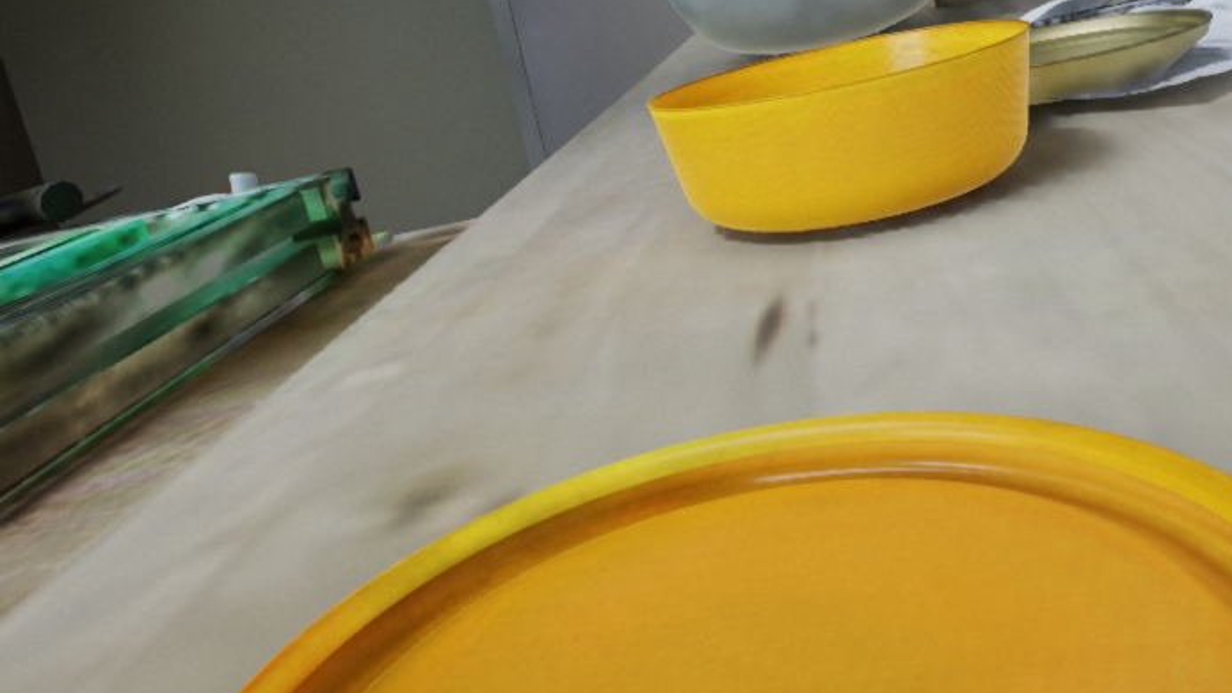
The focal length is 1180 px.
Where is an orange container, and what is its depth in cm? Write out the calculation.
Pixel: (836, 109)
Edge pixels: (674, 168), (1027, 98)
Size in pixels = √((1027 − 674)² + (168 − 98)²) = 360 px
Real size ≈ 6.6 cm
Depth = focal length × real size ÷ size in pixels = 1180 × 6.6 ÷ 360 = 21.6 cm
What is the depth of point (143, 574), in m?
0.134
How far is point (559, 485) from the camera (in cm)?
11.4
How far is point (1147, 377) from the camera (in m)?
0.126
